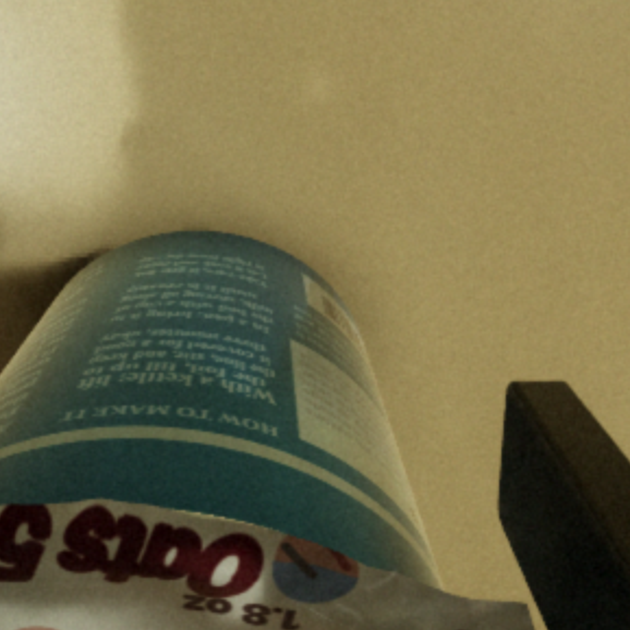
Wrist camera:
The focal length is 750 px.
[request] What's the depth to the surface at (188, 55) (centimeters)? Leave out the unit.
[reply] 12.9
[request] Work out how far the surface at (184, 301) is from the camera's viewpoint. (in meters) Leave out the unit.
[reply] 0.119
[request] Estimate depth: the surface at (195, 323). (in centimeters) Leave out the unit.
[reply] 11.3
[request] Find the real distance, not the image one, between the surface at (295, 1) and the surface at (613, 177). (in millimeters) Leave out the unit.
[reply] 70
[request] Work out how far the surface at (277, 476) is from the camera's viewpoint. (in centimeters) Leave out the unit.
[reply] 8.8
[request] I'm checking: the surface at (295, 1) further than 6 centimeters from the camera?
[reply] yep
